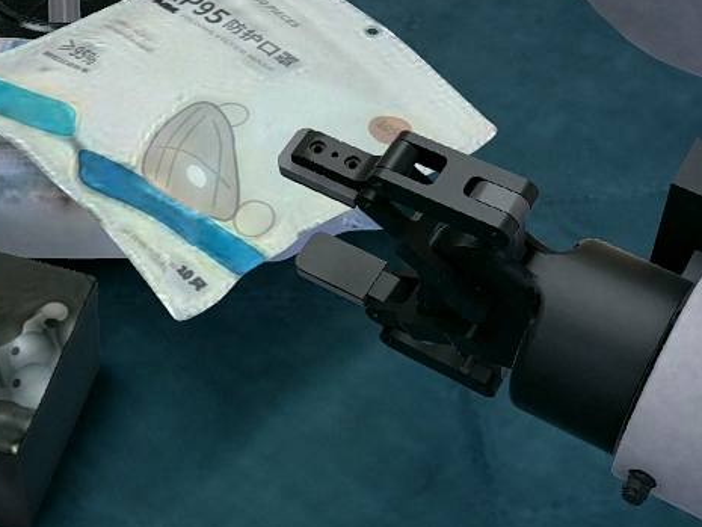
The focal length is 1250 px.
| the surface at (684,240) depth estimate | 503 mm |
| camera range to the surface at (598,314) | 460 mm |
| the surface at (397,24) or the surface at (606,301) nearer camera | The surface at (606,301) |
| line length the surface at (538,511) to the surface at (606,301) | 213 mm |
